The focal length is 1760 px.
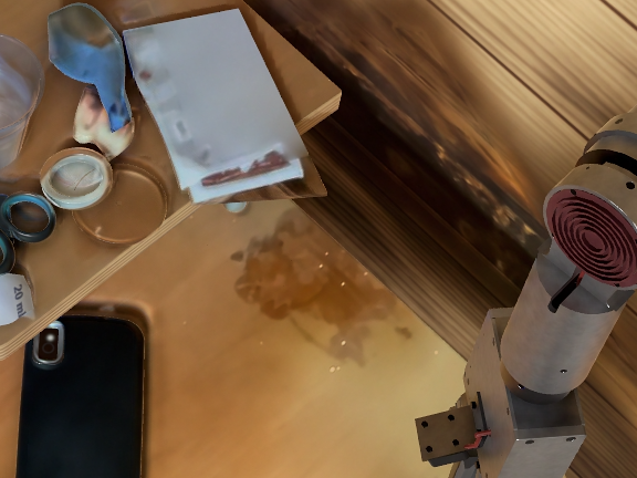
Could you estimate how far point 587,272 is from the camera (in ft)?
2.811

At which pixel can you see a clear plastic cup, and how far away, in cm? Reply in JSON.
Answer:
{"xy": [2, 85], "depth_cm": 110.5}

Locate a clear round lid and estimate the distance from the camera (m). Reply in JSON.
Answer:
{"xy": [124, 220], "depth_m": 1.091}

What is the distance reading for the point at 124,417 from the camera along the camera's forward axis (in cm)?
118.8

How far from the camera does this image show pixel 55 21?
115.4cm

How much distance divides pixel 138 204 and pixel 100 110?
7.1 centimetres

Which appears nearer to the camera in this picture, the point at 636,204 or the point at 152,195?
the point at 636,204

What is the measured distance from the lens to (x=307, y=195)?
1.118 meters

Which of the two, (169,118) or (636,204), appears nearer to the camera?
(636,204)

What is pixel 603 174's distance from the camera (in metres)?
0.825

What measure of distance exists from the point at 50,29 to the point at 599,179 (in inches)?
18.17

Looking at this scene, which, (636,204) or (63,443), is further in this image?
(63,443)

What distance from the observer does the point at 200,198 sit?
1.106 meters

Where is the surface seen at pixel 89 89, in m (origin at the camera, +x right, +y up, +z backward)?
(-0.148, 0.097, -1.135)

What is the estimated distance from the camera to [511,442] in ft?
3.131

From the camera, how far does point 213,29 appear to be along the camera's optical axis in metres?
1.177

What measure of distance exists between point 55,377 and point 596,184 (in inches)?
19.72

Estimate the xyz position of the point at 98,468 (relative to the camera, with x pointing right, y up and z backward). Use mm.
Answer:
(-146, -153, -1166)

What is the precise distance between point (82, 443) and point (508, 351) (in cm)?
36.1

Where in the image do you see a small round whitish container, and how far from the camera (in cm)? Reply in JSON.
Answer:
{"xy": [65, 169], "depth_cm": 110.6}

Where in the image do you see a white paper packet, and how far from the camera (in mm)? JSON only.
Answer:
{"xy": [213, 152], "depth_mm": 1125}
